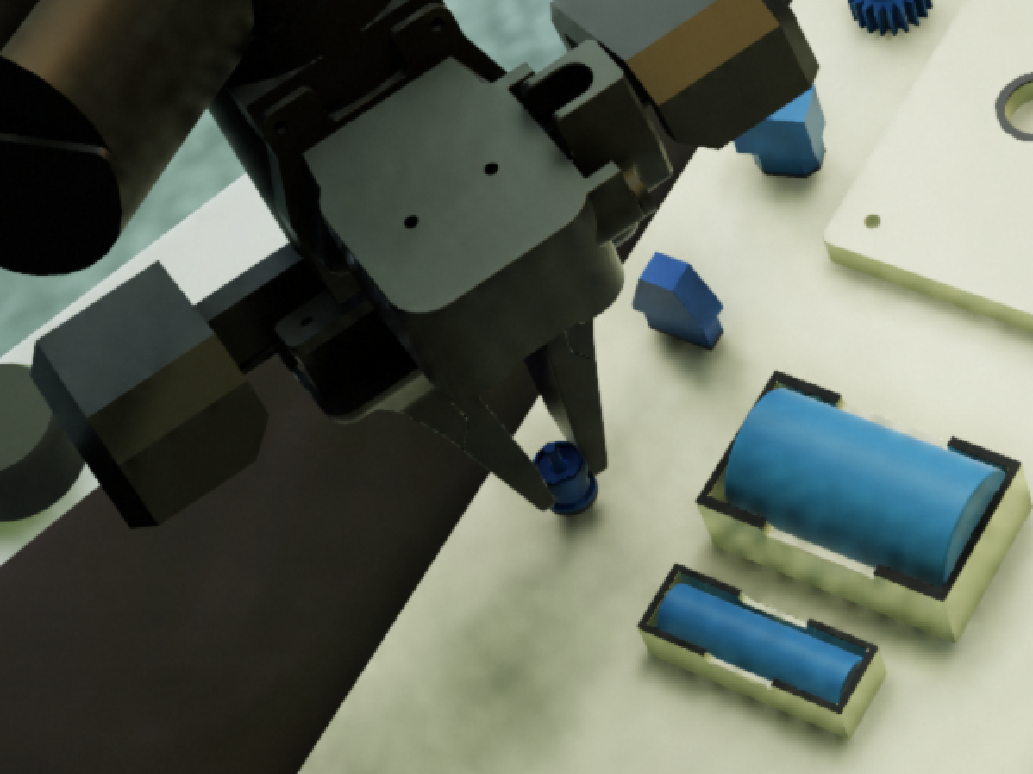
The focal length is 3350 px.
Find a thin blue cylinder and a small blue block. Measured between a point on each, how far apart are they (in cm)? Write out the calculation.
Thin blue cylinder: pixel (830, 680), depth ≈ 76.0 cm
Small blue block: pixel (663, 295), depth ≈ 81.9 cm
Gap across the image ≈ 9.4 cm
Depth gap = 81.9 - 76.0 = 5.9 cm
Total distance = √(gap across the image² + depth gap²) = √(9.4² + 5.9²) = 11.1 cm
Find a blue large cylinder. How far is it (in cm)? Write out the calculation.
Pixel: (863, 486)
Opposite edges: (734, 442), (972, 532)
Apparent size = √((972 - 734)² + (532 - 442)²) = 254 px
Real size ≈ 5.9 cm
Distance = focal length · real size / apparent size = 3350 · 5.9 / 254 = 77.8 cm
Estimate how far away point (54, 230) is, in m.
0.651
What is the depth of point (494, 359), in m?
0.694
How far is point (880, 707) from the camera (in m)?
0.768
